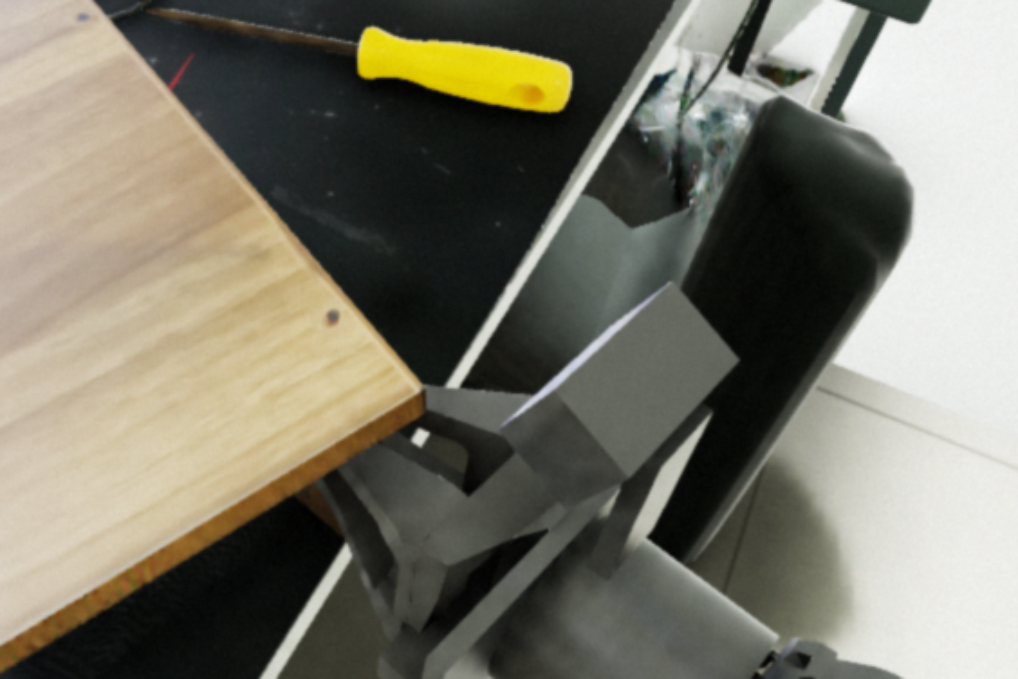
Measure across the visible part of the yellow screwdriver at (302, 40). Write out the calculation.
Physical span ≈ 21.6 cm
Edge pixels: (146, 12), (570, 89)
Span in pixels = sqrt((570 - 146)^2 + (89 - 12)^2) = 431 px
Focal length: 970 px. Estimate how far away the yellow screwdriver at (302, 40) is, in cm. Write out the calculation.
Depth = focal length * physical span / span in pixels = 970 * 21.6 / 431 = 48.6 cm
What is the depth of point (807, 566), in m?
1.222
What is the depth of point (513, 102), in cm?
48.4
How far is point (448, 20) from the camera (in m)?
0.534
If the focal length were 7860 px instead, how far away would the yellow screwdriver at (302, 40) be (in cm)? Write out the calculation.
Depth = focal length * physical span / span in pixels = 7860 * 21.6 / 431 = 393.9 cm
